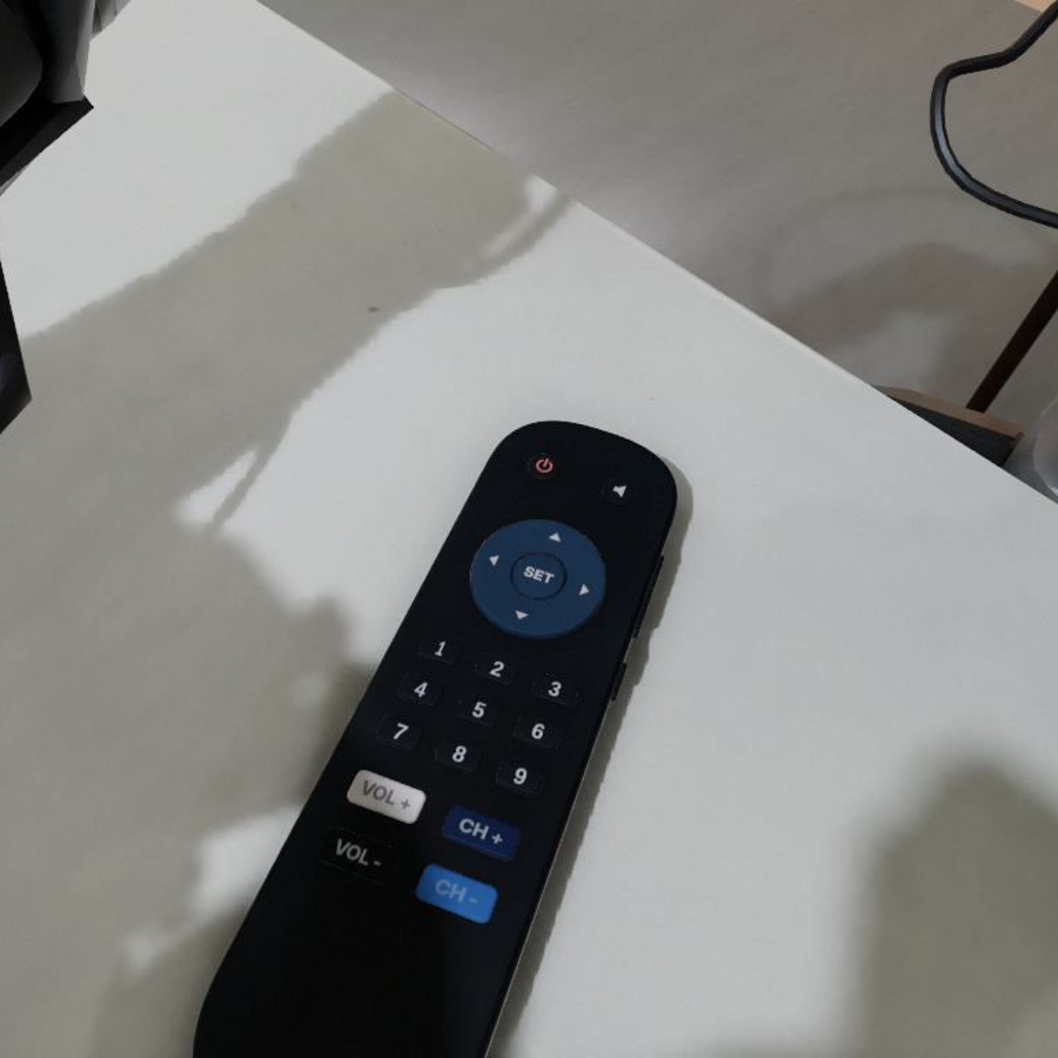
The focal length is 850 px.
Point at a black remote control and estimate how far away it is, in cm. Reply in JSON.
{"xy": [367, 898], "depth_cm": 13.3}
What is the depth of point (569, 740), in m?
0.151
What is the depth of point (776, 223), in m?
1.567
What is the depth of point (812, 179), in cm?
165.4
